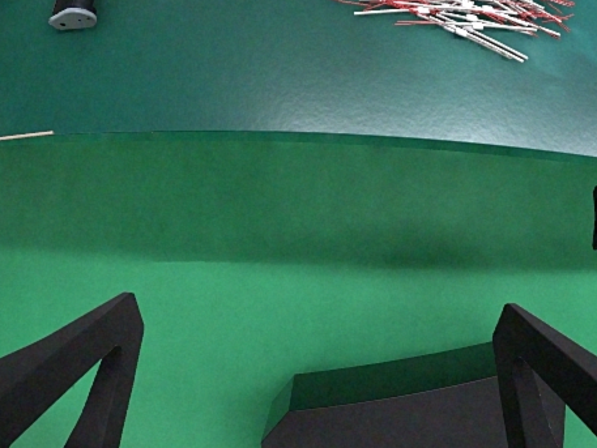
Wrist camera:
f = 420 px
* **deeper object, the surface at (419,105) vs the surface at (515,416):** The surface at (419,105).
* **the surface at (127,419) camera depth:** 97cm.
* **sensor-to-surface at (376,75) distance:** 22cm.
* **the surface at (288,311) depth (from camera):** 96cm.
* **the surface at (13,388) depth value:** 6cm.
